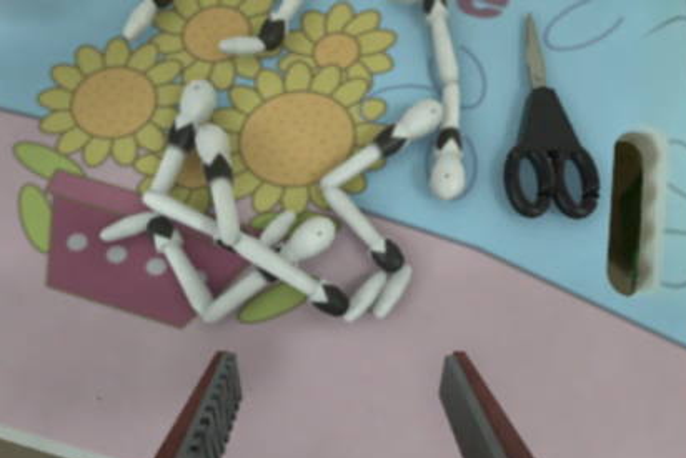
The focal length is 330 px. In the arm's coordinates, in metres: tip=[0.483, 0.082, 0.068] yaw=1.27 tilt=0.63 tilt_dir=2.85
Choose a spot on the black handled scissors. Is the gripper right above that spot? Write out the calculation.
Black handled scissors: at (536, 135)
Where the gripper would land: (338, 360)
Gap right in the image: about 0.114 m
Gap up in the image: about 0.123 m
Image right, in the arm's axes = (cos(yaw), sin(yaw)) = (cos(1.27), sin(1.27)) = (0.296, 0.955)
Image up, in the arm's axes = (-sin(yaw), cos(yaw)) = (-0.955, 0.296)
Move = gap right * image right + gap up * image up = 0.114 * (0.296, 0.955) + 0.123 * (-0.955, 0.296) = (-0.084, 0.145) m
Target = tip + move = (0.483, 0.082) + (-0.084, 0.145) = (0.399, 0.227) m
Length of the move = sqrt((-0.084)^2 + 0.145^2) = 0.168 m
Lined up (within 0.02 m)? 0.168 >= 0.02, so no
